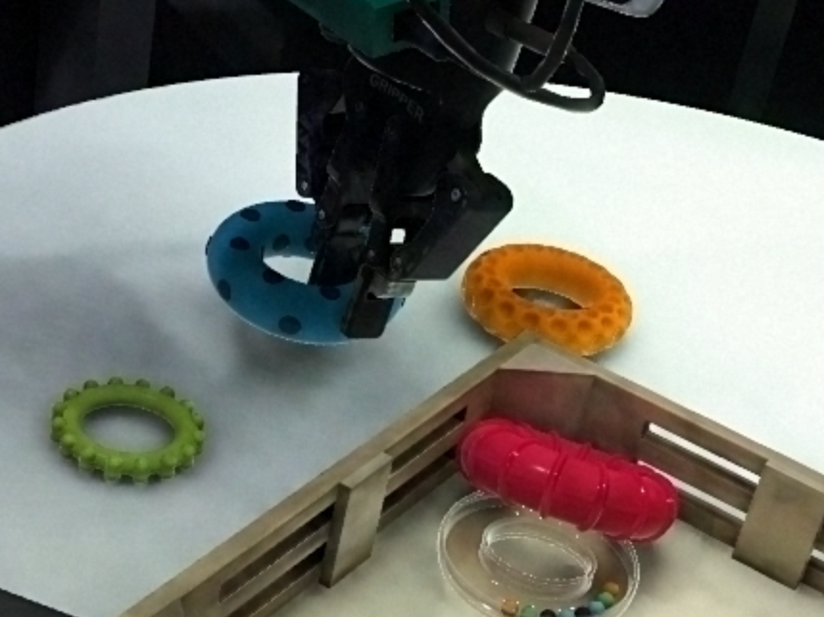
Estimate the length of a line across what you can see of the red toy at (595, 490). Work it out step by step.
Physical size: about 9.4 cm
Edge pixels: (459, 443), (675, 518)
Size in the image = sqrt((675 - 459)^2 + (518 - 443)^2) = 229 px
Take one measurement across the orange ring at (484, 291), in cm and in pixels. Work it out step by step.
Physical size: about 8.8 cm
Edge pixels: (461, 281), (631, 312)
Size in the image = sqrt((631 - 461)^2 + (312 - 281)^2) = 173 px
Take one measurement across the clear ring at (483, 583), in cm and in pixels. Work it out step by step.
Physical size: about 8.1 cm
Edge pixels: (438, 539), (629, 604)
Size in the image = sqrt((629 - 438)^2 + (604 - 539)^2) = 202 px
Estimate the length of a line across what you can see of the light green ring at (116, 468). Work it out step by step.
Physical size: about 6.6 cm
Edge pixels: (51, 424), (205, 436)
Size in the image = sqrt((205 - 51)^2 + (436 - 424)^2) = 154 px
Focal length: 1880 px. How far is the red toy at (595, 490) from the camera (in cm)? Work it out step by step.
Depth = focal length * physical size / size in the image = 1880 * 9.4 / 229 = 77.2 cm
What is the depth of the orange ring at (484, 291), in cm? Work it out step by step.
Depth = focal length * physical size / size in the image = 1880 * 8.8 / 173 = 95.6 cm
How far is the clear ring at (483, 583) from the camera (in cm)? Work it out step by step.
Depth = focal length * physical size / size in the image = 1880 * 8.1 / 202 = 75.4 cm
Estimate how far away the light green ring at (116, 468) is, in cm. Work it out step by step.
Depth = focal length * physical size / size in the image = 1880 * 6.6 / 154 = 80.6 cm
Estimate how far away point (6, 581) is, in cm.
73.4
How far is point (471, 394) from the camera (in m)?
0.811
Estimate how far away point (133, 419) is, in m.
0.839
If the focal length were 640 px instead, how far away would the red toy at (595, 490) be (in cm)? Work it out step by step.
Depth = focal length * physical size / size in the image = 640 * 9.4 / 229 = 26.3 cm
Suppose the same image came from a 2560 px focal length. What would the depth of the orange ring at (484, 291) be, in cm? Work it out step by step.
Depth = focal length * physical size / size in the image = 2560 * 8.8 / 173 = 130.2 cm
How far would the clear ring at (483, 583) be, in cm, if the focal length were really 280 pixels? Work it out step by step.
Depth = focal length * physical size / size in the image = 280 * 8.1 / 202 = 11.2 cm
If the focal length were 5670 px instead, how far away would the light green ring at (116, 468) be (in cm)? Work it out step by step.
Depth = focal length * physical size / size in the image = 5670 * 6.6 / 154 = 243.0 cm
